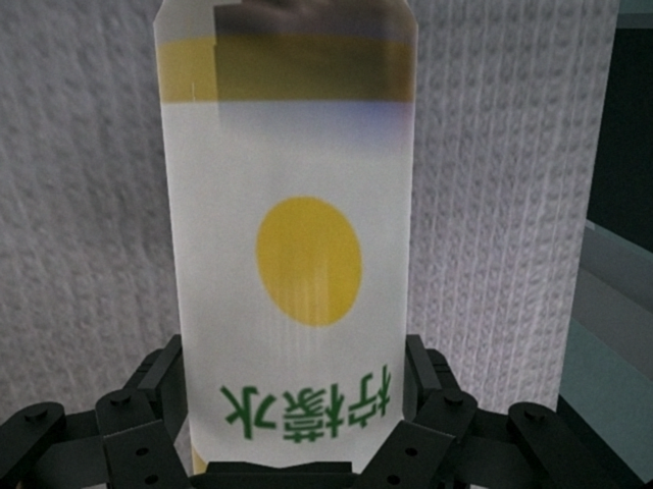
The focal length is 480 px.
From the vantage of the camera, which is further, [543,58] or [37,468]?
[543,58]

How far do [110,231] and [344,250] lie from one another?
12.3cm

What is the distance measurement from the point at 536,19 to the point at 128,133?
17.3cm

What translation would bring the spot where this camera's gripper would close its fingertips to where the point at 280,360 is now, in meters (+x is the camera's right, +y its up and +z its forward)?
(-0.002, 0.011, -0.047)

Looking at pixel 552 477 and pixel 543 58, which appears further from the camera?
pixel 543 58

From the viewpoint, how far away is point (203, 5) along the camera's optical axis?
10.5 centimetres

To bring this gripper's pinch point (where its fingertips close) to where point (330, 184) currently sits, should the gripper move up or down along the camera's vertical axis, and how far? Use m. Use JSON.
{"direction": "up", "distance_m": 0.054}

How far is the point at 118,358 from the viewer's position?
0.224m

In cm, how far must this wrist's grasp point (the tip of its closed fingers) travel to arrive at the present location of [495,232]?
12.8

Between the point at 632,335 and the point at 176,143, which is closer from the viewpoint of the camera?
the point at 176,143

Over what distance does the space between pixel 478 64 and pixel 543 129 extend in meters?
0.048

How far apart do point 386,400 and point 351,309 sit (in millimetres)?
35

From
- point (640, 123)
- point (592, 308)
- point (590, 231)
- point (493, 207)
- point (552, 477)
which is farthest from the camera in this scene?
point (590, 231)

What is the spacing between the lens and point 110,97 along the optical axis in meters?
0.178

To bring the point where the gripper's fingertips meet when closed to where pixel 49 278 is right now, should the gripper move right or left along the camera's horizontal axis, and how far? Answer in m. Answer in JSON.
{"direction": "left", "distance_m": 0.105}

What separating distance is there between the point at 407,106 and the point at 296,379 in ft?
0.250

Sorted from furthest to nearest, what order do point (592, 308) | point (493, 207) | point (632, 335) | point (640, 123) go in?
point (592, 308) > point (632, 335) > point (640, 123) > point (493, 207)

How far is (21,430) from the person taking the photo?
11.2 centimetres

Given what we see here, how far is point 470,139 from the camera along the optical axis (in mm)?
218

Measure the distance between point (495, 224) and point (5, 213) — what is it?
0.215m

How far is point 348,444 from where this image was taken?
134 millimetres

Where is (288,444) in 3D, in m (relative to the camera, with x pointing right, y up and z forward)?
(-0.010, -0.054, 0.129)

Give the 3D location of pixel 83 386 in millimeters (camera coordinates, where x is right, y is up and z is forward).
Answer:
(-114, -66, 225)

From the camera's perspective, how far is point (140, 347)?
22.4 cm

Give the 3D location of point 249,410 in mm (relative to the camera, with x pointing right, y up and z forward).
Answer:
(-20, -44, 128)

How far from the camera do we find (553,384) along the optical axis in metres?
0.300

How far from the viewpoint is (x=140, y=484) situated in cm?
8.9
